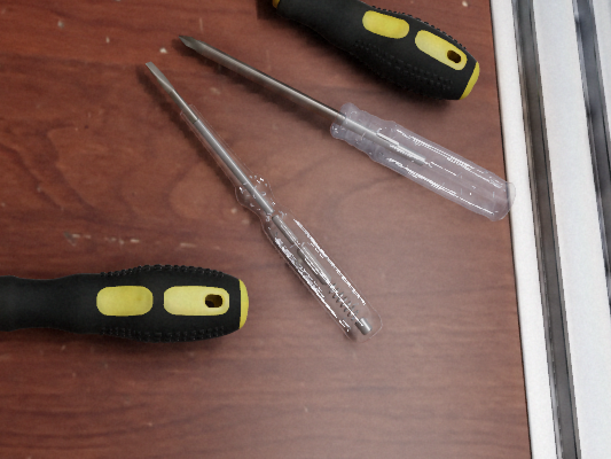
> How far off is the spot at pixel x=98, y=215 from the small clear handled screwdriver at pixel x=338, y=303?
approx. 9.1 cm
> Along the viewing direction, how far away is the small clear handled screwdriver at pixel x=338, y=303?
approx. 37.3 cm
> What depth would a depth sensor at the camera report for the spot at pixel x=359, y=429?
approx. 37.4 cm
